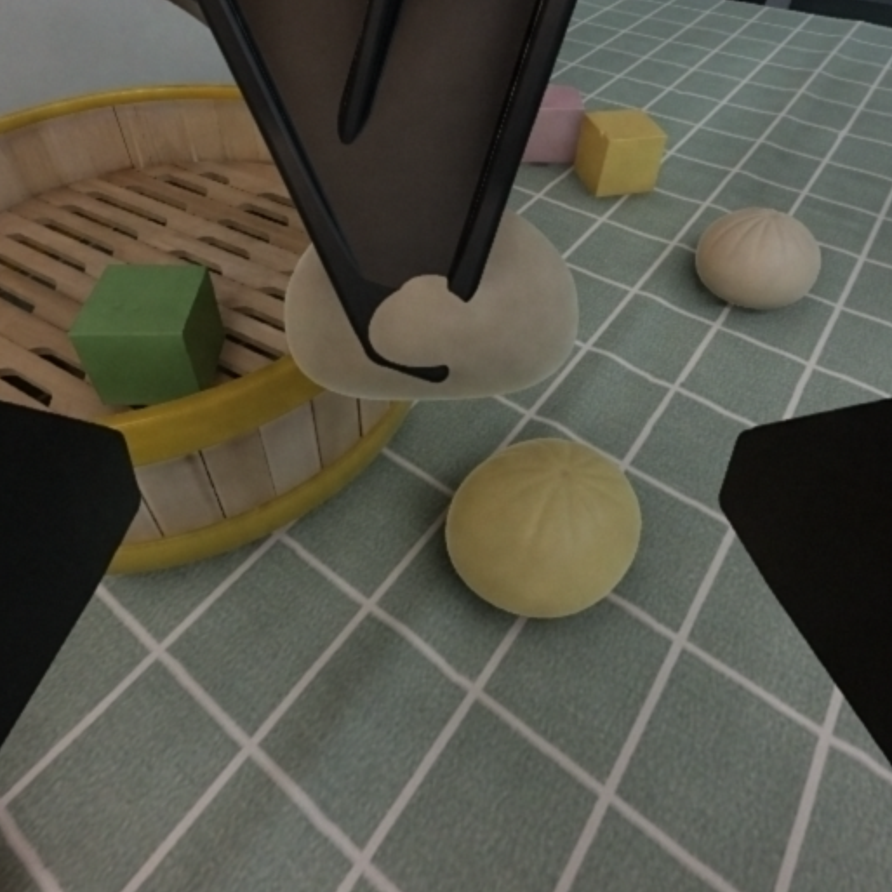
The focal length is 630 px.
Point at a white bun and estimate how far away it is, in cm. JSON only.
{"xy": [519, 299], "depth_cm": 9.3}
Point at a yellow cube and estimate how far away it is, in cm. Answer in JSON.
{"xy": [612, 169], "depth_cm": 34.1}
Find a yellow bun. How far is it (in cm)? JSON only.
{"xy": [538, 520], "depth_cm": 17.0}
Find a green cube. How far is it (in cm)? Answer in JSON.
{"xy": [145, 341], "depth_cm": 18.9}
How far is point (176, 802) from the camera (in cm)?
15.6
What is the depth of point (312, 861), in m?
0.15
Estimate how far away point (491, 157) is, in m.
0.09
